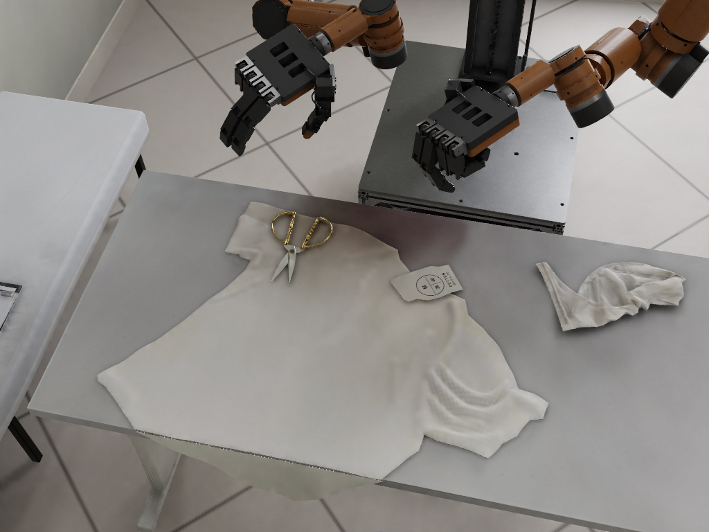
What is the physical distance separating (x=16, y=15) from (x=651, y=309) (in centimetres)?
199.7

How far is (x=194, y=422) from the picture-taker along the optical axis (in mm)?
1674

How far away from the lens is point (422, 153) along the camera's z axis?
173.3cm

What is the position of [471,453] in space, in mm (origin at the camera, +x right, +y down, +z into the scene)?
(203, 326, 1631)

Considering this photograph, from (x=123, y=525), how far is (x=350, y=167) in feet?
4.304

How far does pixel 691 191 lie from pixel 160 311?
1835 millimetres

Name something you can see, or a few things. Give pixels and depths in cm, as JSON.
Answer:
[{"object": "gold handled scissors", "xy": [291, 264], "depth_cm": 187.2}]

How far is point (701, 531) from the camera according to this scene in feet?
5.047

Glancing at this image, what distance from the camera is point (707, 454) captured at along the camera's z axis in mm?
1619

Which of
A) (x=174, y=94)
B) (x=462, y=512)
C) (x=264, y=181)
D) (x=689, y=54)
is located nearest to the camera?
(x=689, y=54)

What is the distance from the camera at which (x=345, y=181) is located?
2.985 m

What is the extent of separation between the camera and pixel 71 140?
8.390 feet

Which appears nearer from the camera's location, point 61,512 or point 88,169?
point 61,512

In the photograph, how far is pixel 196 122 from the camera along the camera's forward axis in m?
3.159

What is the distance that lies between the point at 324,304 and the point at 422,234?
0.863 feet

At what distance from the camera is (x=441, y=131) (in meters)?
1.697

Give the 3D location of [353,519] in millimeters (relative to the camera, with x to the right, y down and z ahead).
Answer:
(-3, 627, 2314)

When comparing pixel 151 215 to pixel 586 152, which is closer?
pixel 151 215
